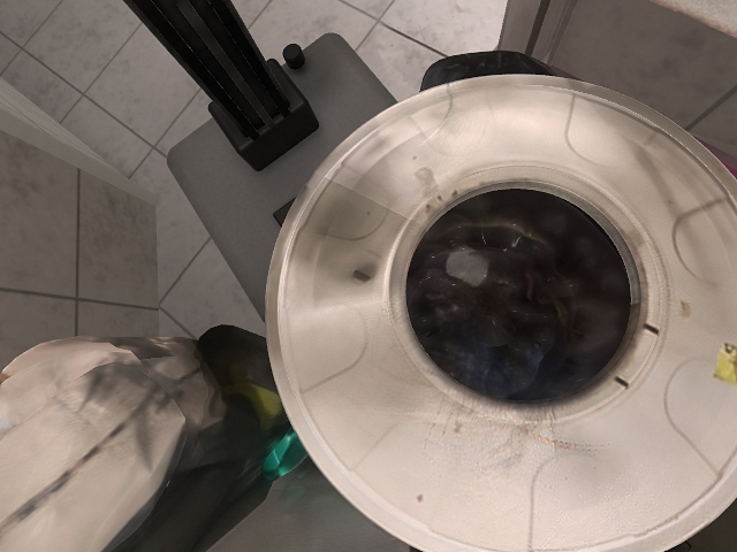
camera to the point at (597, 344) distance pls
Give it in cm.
Roughly 44.1cm.
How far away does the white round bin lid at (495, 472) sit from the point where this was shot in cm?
Roughly 28.7cm.
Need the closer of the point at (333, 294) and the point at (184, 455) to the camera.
The point at (333, 294).
